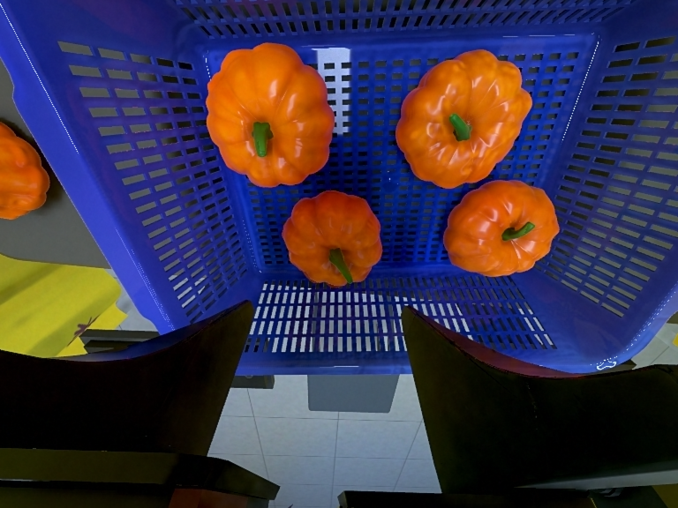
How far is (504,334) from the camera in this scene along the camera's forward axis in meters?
0.207

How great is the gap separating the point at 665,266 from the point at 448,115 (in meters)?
0.162

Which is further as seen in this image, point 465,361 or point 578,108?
point 578,108

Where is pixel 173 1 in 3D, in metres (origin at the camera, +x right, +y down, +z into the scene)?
(-0.082, -0.126, 0.126)

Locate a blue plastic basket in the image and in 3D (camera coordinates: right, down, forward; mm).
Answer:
(577, 320), at (193, 54, 205)

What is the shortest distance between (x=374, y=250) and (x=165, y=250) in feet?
0.470

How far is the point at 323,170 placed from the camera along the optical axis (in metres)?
0.209

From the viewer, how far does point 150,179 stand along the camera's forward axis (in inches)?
5.73

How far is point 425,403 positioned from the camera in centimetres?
11.2

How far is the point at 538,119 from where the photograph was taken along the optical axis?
19.0cm

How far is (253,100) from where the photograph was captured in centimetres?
14.0

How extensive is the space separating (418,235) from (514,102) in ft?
0.390

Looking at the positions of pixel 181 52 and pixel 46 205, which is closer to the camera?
pixel 181 52

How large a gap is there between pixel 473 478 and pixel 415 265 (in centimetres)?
19.2

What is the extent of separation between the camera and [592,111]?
177mm

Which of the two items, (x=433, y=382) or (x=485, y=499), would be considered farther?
(x=433, y=382)

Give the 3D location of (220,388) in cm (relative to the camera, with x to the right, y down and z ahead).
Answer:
(-5.2, 5.9, 11.2)

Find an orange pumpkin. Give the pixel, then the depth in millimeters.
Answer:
[341, 224], 188 millimeters

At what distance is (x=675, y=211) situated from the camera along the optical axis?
5.81 inches
